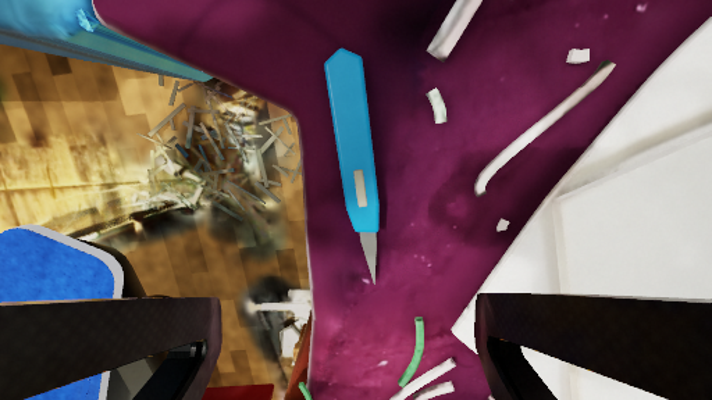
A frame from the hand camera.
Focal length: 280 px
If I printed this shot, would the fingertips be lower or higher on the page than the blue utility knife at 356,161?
The fingertips are lower in the shot.
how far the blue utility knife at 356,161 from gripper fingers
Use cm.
approx 14.5 cm
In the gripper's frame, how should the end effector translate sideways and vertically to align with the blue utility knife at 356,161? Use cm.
Go 0.2 cm to the right and 5.3 cm up.
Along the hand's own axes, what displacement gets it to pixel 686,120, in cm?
The fingertips will meet pixel 686,120 after a gripper-frame move of 19.7 cm to the right, 7.5 cm up and 10.1 cm forward.
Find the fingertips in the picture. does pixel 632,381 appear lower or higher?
In the picture, pixel 632,381 appears lower than the fingertips.
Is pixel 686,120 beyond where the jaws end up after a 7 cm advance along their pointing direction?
Yes
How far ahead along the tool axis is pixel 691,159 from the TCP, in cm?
It's 9.2 cm.
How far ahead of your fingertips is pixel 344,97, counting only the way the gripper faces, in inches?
5.0 in ahead.
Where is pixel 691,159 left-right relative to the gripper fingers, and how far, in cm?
19.1 cm to the right or so.
